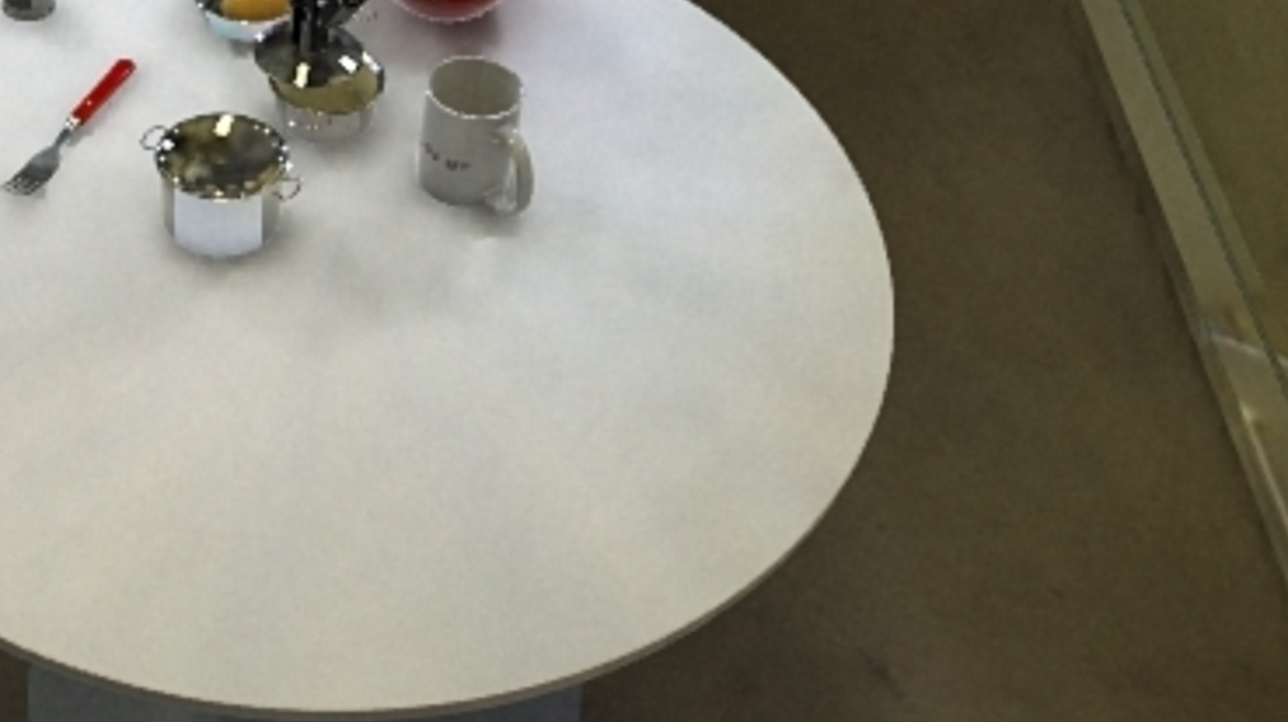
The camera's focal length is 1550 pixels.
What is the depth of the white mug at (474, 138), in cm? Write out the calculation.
Real size ≈ 12.2 cm
Opposite edges: (474, 56), (474, 204)
Size in the image = 204 - 56 = 148 px
Depth = focal length * real size / size in the image = 1550 * 12.2 / 148 = 127.8 cm
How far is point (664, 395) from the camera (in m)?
1.159
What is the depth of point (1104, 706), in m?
1.853
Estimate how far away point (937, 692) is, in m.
1.832
